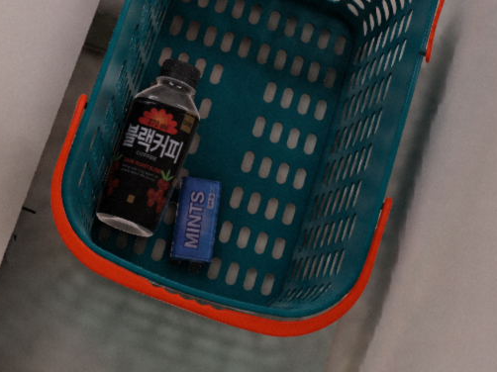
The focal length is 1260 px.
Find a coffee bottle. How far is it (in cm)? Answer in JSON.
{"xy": [137, 177], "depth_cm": 115.1}
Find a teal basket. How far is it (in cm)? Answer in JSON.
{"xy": [209, 163], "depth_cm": 123.0}
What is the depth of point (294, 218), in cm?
122.4
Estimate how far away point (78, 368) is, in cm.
116.6
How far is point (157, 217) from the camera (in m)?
1.156
